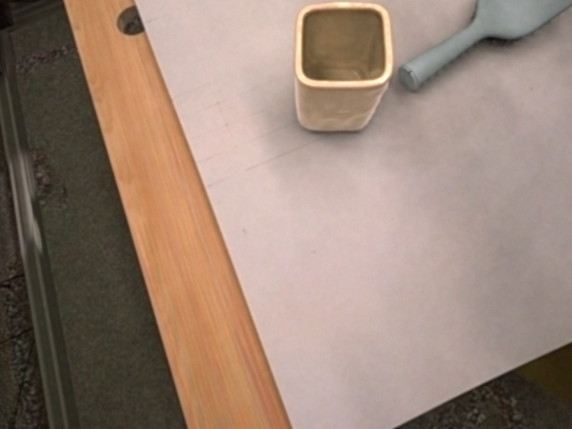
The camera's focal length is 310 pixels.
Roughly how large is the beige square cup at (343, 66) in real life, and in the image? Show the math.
Real span ≈ 12.1 cm
Endpoints: (343, 2), (343, 130)
Apparent span = 130 − 2 = 128 px
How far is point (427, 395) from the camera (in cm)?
28.7
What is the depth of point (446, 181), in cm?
33.5
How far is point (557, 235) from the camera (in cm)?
31.5
